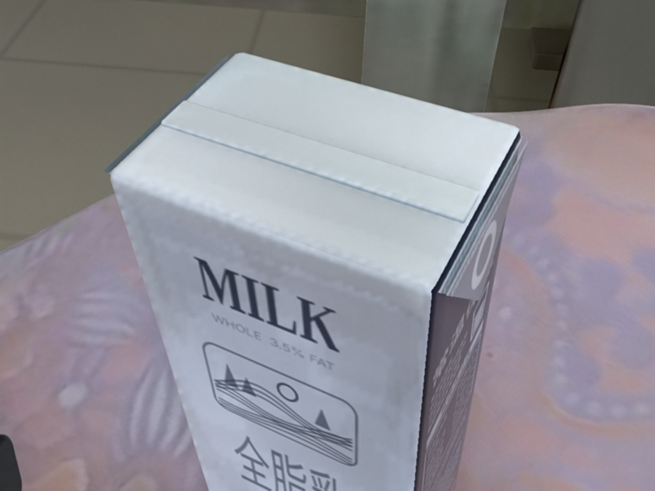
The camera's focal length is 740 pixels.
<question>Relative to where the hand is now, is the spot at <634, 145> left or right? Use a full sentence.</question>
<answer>To reach the spot at <634, 145>, the hand has to go right.</answer>
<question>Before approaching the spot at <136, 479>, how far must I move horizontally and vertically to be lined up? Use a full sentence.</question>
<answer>To face the spot at <136, 479> head-on, the hand should translate 2 in left and 4 in down.</answer>
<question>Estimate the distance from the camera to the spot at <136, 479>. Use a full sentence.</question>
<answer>The distance from the camera to the spot at <136, 479> is 9 in.</answer>
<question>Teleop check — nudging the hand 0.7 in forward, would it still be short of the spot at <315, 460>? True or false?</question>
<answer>True.</answer>
